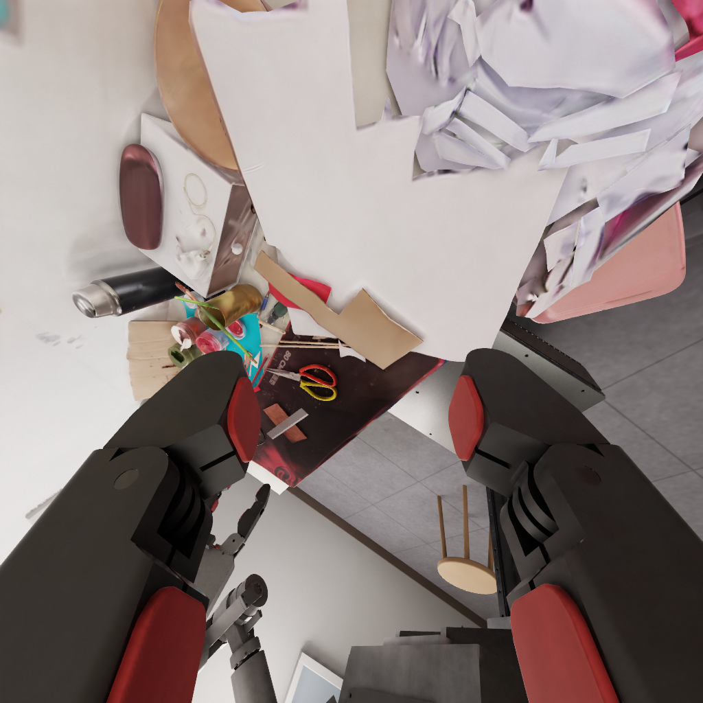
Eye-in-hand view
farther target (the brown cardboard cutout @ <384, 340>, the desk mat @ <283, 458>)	The desk mat.
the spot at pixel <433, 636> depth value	34.1 centimetres.
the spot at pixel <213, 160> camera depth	37.1 centimetres.
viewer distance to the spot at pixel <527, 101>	23.3 centimetres.
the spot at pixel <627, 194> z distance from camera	27.6 centimetres.
